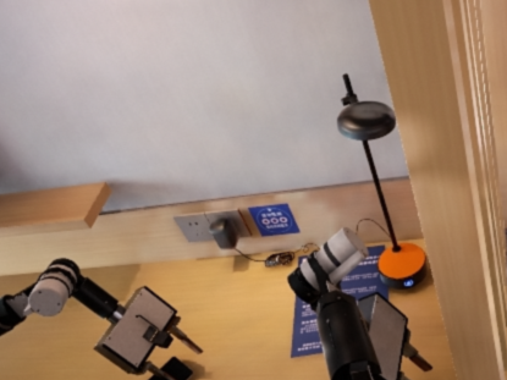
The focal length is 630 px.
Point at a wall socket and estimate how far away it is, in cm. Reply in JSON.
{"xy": [180, 220], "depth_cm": 147.8}
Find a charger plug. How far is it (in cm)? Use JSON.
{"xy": [229, 235], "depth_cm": 142.8}
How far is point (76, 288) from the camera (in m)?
1.149
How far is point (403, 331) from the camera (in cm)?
105.7
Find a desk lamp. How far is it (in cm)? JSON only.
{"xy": [367, 121], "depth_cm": 102.0}
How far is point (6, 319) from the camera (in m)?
1.092
